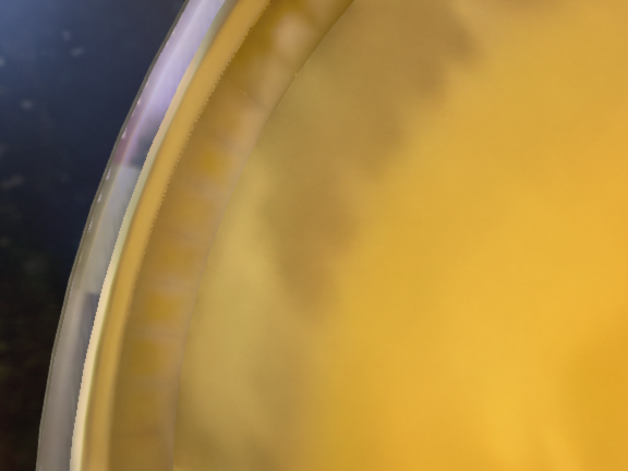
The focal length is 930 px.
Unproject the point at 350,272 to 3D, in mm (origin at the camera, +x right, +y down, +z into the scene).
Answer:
(7, 7, 178)

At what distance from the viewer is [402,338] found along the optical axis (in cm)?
18.0

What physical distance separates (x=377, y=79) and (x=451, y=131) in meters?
0.018

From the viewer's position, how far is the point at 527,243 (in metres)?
0.183

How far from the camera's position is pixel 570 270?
185 mm

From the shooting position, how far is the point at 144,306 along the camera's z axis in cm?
16.8

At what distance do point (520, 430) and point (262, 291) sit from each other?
58 millimetres

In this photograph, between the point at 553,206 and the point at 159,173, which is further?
the point at 553,206

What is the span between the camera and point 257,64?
17.0 cm

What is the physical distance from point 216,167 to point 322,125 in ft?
0.072

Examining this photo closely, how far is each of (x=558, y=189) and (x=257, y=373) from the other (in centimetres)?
6.9

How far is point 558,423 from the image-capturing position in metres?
0.186

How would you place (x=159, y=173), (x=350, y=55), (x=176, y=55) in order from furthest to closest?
1. (x=350, y=55)
2. (x=159, y=173)
3. (x=176, y=55)

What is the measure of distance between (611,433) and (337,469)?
56 mm

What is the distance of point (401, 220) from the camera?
17.9cm

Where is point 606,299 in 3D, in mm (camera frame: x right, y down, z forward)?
(58, 13, 186)

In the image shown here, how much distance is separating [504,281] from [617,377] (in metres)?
0.031

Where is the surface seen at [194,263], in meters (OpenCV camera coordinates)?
(-0.022, 0.005, 0.172)

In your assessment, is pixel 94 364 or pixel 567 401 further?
pixel 567 401

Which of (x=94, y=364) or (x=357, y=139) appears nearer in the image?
(x=94, y=364)

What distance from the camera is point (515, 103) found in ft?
0.595

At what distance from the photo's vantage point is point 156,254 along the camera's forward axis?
16.7 centimetres

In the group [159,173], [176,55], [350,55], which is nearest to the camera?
[176,55]
